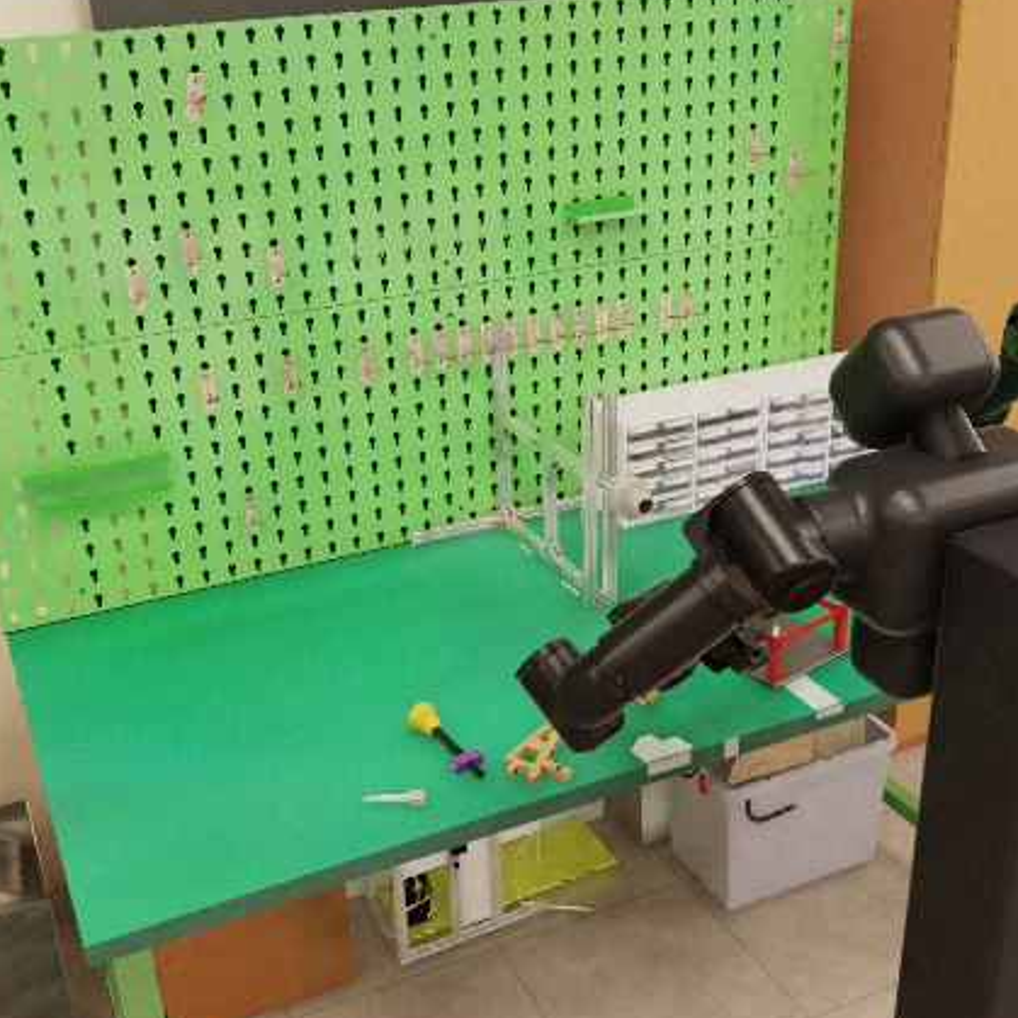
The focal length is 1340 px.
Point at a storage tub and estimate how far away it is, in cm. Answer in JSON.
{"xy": [790, 815], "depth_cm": 280.8}
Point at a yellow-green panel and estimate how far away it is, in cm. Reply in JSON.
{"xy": [552, 861], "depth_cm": 298.6}
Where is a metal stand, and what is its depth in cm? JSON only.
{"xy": [635, 494], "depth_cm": 219.7}
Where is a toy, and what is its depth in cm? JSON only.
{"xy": [426, 717], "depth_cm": 202.7}
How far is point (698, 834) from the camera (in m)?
2.884
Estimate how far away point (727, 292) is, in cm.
278.8
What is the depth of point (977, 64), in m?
2.676
